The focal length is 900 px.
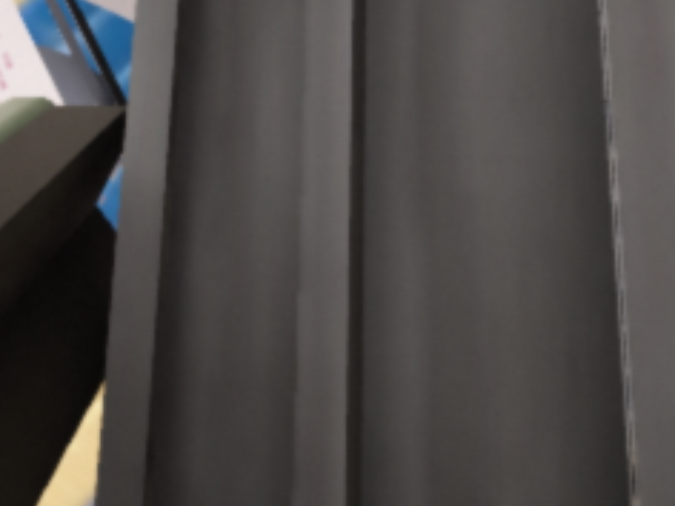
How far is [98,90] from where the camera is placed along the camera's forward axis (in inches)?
10.55

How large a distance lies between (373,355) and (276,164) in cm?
2.0

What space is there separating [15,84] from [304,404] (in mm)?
167

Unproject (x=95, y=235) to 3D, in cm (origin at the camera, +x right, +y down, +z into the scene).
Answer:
(-2.5, -0.2, 9.5)

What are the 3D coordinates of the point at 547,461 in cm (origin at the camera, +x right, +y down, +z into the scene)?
(1.6, 1.6, 6.8)

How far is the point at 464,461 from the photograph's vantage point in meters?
0.069

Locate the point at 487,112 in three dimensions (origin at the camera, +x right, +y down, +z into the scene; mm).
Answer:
(13, -12, 77)

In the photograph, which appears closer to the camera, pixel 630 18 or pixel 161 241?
pixel 630 18

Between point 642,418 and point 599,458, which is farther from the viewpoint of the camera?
point 599,458

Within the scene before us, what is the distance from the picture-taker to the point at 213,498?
0.241 feet

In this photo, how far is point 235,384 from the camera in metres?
0.076

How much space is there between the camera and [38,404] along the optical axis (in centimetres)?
7.3

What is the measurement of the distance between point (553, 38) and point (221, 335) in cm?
3.8

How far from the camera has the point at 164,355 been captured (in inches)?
3.09

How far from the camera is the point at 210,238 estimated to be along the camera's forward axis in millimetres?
81

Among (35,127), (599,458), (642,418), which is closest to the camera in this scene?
(642,418)

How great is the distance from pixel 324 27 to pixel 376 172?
1.3 cm

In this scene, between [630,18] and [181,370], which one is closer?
[630,18]

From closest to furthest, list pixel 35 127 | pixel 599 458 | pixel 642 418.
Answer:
pixel 642 418
pixel 599 458
pixel 35 127

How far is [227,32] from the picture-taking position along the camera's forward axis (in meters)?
0.087

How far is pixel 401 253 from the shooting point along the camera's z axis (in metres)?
0.076
